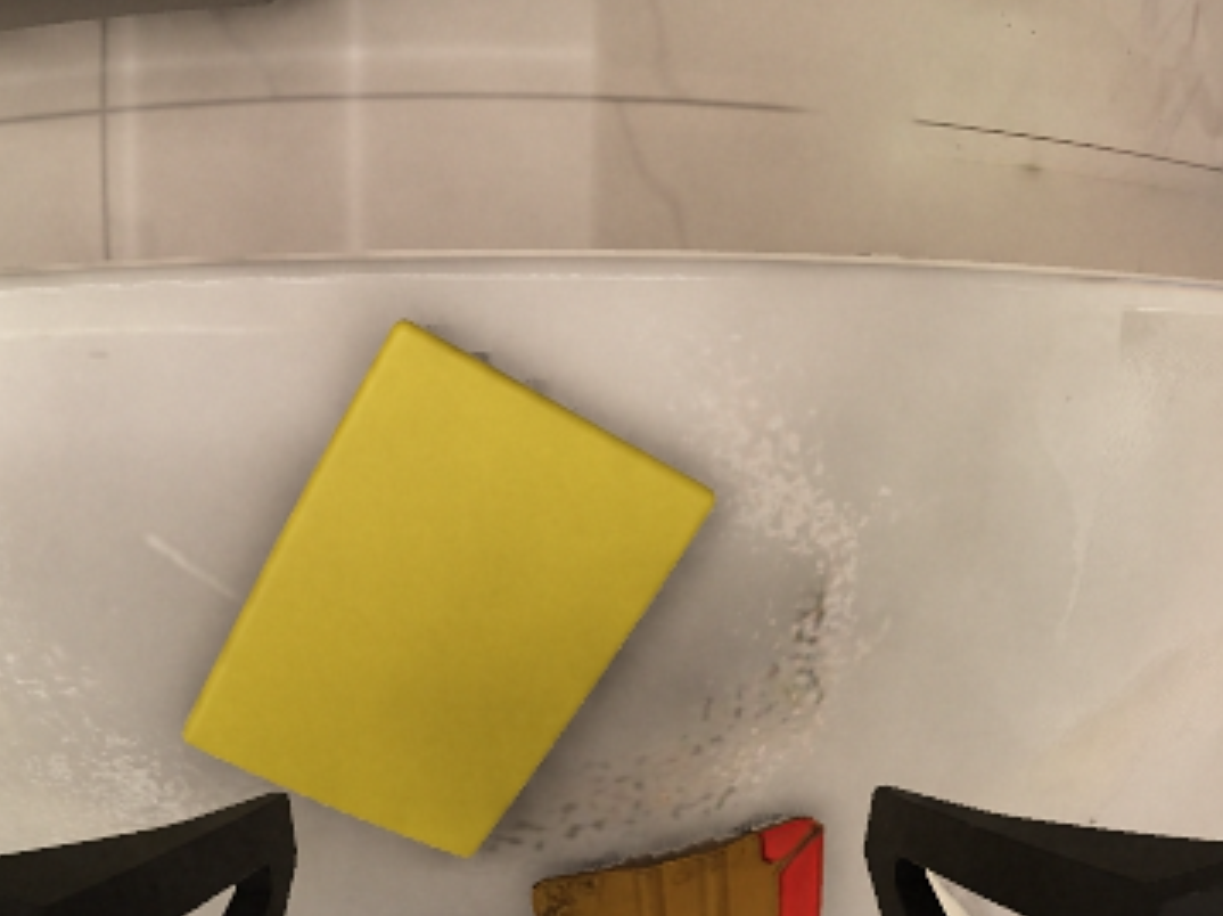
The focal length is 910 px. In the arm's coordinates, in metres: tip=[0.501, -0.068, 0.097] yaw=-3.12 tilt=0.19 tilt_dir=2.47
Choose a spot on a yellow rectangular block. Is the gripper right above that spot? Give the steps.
Yellow rectangular block: at (490, 531)
Spot straight below the gripper: (550, 713)
Offset right in the image ≈ -0.011 m
Offset up in the image ≈ 0.041 m
Image right, in the arm's axes = (cos(yaw), sin(yaw)) = (cos(-3.12), sin(-3.12)) = (-1.000, -0.022)
Image up, in the arm's axes = (-sin(yaw), cos(yaw)) = (0.022, -1.000)
Move = offset right × image right + offset up × image up = -0.011 × (-1.000, -0.022) + 0.041 × (0.022, -1.000) = (0.012, -0.041) m
Goal = tip + move = (0.501, -0.068) + (0.012, -0.041) = (0.513, -0.109) m
Length of the move = √(0.012² + (-0.041)²) = 0.043 m
Lined up (within 0.02 m)? 0.043 ≥ 0.02, so no
